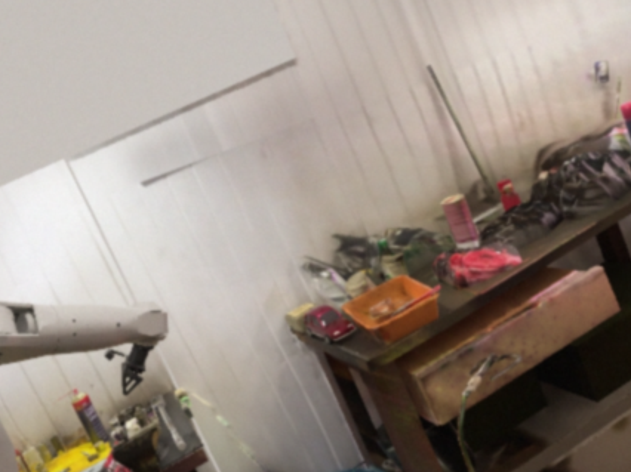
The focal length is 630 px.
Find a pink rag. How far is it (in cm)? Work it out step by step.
Pixel: (477, 258)
Endpoints: (463, 271), (515, 247)
Span in the image = sqrt((515 - 463)**2 + (271 - 247)**2) = 57 px
True span ~ 18.5 cm
Depth = focal length * true span / span in the image = 630 * 18.5 / 57 = 204.5 cm
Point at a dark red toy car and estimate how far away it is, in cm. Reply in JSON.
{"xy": [329, 326], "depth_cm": 211.0}
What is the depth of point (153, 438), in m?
1.636
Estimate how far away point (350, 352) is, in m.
1.971
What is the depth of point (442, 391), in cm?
190.0
